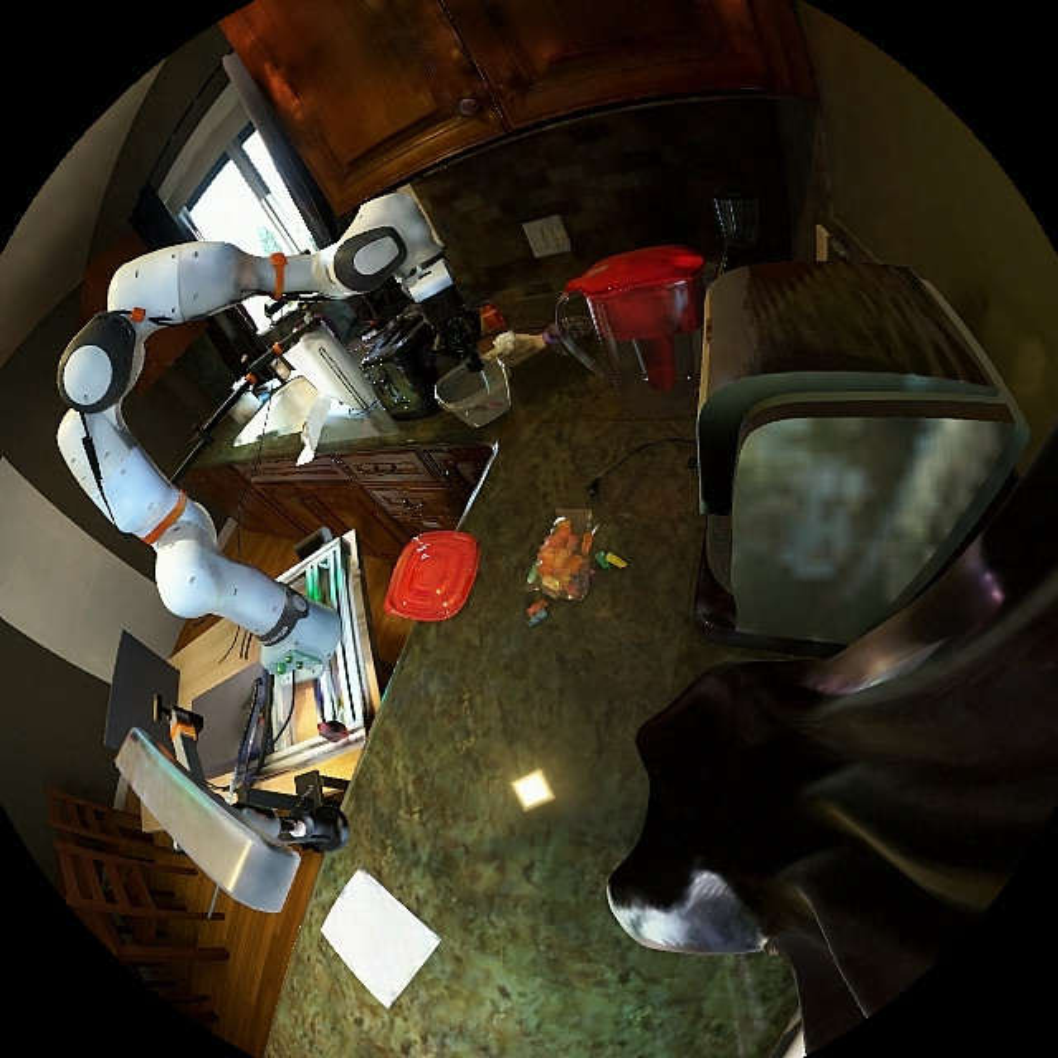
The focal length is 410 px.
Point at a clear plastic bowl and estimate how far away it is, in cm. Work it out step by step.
Pixel: (480, 404)
Endpoints: (447, 411), (510, 369)
Size in the image = sqrt((510 - 447)^2 + (411 - 369)^2) = 76 px
Real size ≈ 14.9 cm
Depth = focal length * real size / size in the image = 410 * 14.9 / 76 = 80.4 cm
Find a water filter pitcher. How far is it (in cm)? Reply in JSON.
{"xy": [657, 361], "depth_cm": 55.4}
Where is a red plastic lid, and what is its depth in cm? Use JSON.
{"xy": [433, 567], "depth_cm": 63.9}
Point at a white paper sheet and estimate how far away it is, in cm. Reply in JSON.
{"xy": [404, 944], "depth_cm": 31.2}
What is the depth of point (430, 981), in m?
0.274
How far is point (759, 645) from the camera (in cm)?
39.6
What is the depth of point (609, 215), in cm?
85.0
